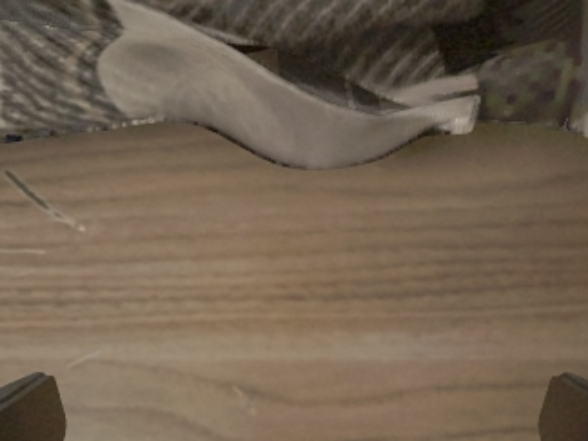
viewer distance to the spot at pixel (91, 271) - 36.6 centimetres.
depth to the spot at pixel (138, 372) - 36.2 centimetres.
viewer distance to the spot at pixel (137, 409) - 36.0 centimetres.
